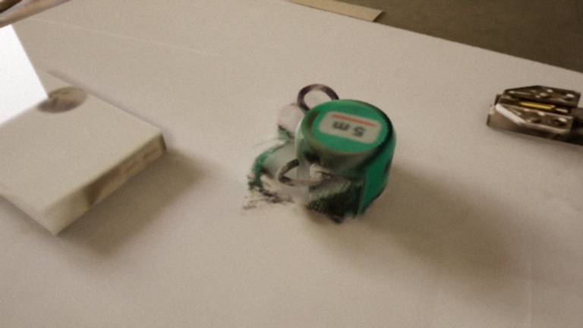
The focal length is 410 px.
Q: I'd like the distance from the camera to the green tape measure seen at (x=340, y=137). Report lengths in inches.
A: 9.2 in.
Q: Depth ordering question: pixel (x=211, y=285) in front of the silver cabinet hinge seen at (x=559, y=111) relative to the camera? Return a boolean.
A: True
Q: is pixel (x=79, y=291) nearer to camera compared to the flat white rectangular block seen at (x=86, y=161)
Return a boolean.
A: True
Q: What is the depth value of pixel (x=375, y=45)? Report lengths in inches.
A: 15.8 in.
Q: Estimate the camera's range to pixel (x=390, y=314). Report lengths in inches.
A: 7.8 in.
